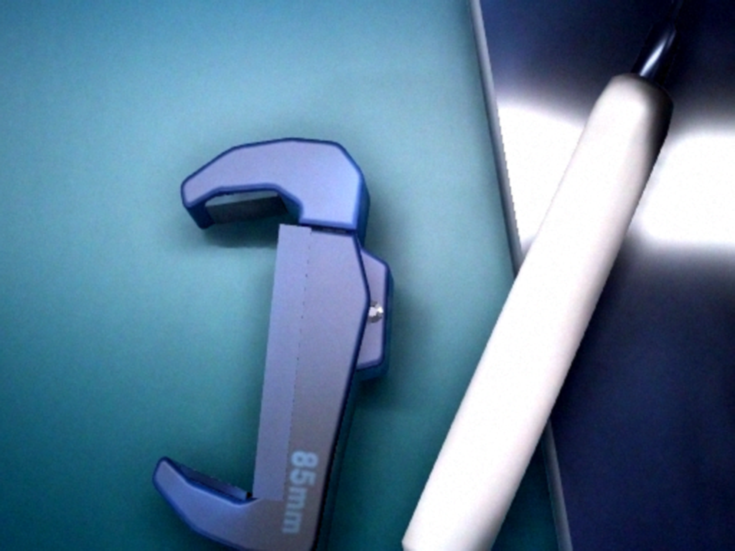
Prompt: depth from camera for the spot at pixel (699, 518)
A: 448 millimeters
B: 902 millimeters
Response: A

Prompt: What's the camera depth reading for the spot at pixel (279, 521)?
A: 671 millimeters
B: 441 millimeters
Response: B

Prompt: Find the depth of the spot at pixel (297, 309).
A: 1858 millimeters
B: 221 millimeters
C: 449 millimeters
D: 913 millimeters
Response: C

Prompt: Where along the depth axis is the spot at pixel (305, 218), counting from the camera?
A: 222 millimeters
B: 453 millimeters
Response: B

